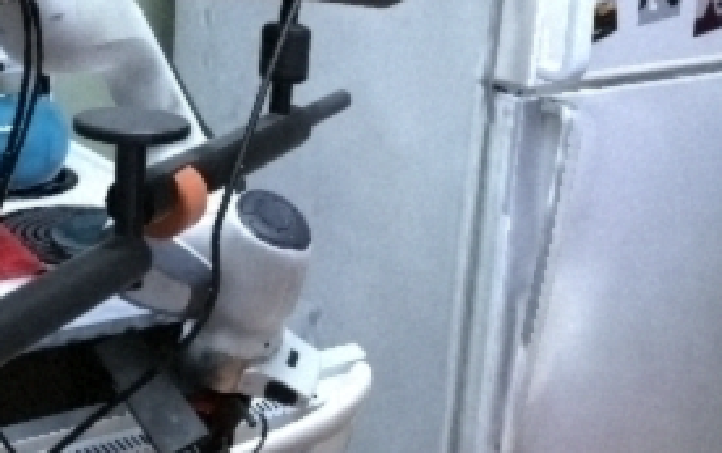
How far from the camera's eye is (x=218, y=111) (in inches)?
89.42

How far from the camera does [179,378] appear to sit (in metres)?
1.375

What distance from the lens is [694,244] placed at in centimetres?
206.8

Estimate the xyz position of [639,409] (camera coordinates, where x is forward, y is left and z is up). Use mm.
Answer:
(2099, -386, -254)

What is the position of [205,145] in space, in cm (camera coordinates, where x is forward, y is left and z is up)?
(89.6, 8.9, 4.7)

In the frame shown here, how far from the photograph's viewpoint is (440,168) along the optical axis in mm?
1898

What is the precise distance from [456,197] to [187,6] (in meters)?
0.629

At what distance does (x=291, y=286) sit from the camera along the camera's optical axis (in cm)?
132.0

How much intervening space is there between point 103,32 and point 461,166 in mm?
728

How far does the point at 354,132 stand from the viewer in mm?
2024

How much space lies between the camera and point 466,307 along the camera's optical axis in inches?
74.49

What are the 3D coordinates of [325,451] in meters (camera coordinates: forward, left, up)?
(1.737, 0.040, -0.255)

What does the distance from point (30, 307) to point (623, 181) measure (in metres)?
1.316

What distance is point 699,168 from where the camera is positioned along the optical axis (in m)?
2.025

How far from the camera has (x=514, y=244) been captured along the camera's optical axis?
72.16 inches
